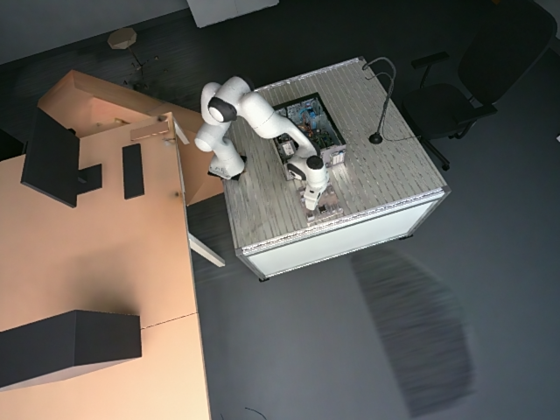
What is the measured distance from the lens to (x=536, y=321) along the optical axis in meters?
1.78

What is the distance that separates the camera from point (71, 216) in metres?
1.73

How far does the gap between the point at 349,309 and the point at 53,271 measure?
1.94 m

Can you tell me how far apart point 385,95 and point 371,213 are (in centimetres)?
88.1

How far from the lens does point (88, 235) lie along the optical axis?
1656 mm

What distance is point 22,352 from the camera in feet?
3.23

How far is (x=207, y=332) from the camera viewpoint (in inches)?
80.03

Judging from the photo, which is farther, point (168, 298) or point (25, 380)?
point (168, 298)

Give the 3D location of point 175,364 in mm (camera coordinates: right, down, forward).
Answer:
(-507, 748, 1286)

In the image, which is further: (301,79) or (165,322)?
(301,79)

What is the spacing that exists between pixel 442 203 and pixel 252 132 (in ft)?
5.47

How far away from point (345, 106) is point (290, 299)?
145.8 centimetres

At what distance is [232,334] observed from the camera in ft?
6.57

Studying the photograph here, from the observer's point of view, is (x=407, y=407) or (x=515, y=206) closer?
(x=407, y=407)

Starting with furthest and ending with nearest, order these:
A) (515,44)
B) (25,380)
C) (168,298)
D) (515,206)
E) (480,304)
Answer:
(515,206) → (480,304) → (515,44) → (168,298) → (25,380)

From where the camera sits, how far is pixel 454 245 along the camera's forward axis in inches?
81.16

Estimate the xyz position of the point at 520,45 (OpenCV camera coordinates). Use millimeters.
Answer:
(1437, -982, 1587)

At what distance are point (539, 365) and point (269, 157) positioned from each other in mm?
2154

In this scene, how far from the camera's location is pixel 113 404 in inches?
49.06

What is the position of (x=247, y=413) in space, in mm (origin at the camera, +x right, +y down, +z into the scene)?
(-220, 1365, 1780)

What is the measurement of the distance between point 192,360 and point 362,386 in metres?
1.17

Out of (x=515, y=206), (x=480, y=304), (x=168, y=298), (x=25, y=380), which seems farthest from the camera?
(x=515, y=206)

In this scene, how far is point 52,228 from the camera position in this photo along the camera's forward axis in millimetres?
1711
